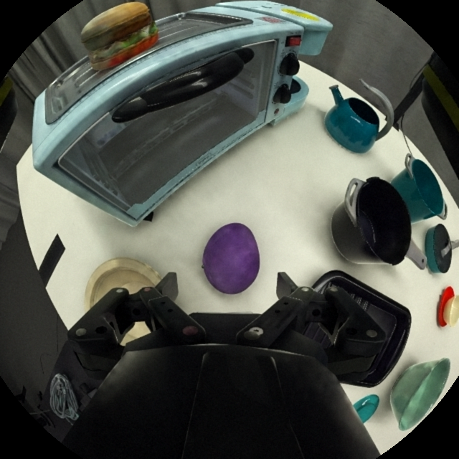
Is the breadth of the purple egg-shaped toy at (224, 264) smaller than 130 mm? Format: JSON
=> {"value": true}
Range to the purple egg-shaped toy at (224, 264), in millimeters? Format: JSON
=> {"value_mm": 194}
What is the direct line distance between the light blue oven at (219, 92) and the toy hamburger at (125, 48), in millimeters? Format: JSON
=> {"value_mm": 107}
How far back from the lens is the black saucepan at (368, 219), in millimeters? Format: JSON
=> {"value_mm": 265}
